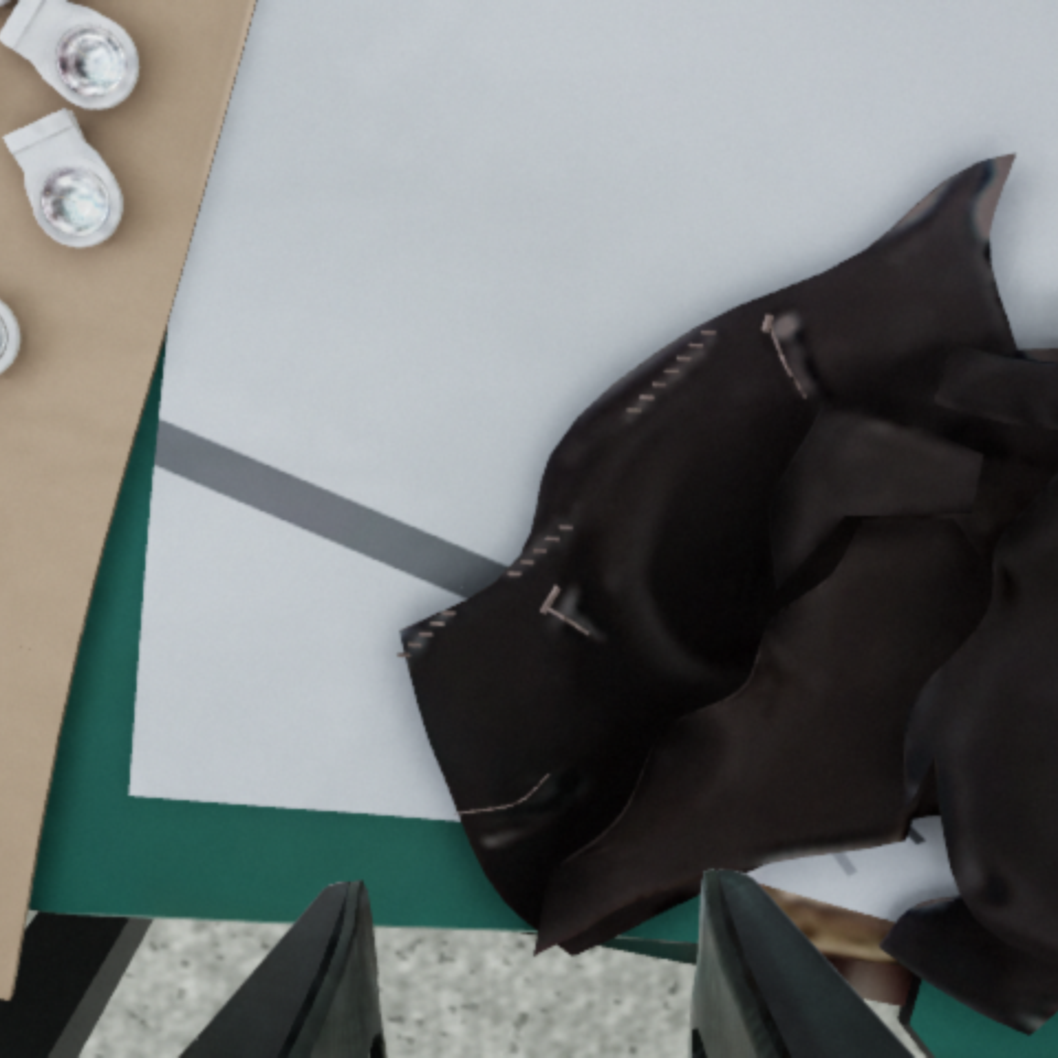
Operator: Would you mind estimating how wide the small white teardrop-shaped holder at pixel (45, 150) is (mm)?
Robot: 20
